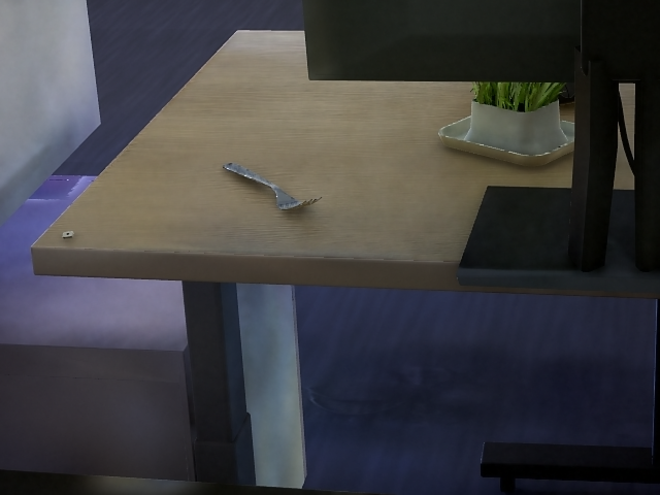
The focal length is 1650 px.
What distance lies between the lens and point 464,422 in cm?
279.0

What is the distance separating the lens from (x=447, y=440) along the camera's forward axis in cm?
273.5

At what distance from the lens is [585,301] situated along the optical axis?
3.203m

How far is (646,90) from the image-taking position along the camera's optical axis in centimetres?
135.1

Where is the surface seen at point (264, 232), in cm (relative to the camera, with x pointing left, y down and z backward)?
(6.1, -1.4, -155.0)

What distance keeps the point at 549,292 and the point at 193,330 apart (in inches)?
20.65

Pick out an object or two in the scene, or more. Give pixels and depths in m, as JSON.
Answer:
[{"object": "silver fork", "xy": [283, 201], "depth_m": 1.611}]

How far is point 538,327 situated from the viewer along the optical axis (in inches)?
122.43

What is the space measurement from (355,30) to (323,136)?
0.290 meters

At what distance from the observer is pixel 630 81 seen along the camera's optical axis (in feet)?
4.906

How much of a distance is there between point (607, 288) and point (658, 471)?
117.0cm

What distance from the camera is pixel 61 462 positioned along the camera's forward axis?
1989 millimetres

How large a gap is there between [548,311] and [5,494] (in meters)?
1.554

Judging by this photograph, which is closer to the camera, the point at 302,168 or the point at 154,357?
the point at 302,168

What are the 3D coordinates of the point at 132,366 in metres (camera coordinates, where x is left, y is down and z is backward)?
(0.229, 0.138, -1.915)

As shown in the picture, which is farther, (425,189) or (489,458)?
(489,458)

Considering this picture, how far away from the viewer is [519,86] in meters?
1.669

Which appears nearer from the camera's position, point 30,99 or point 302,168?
point 302,168
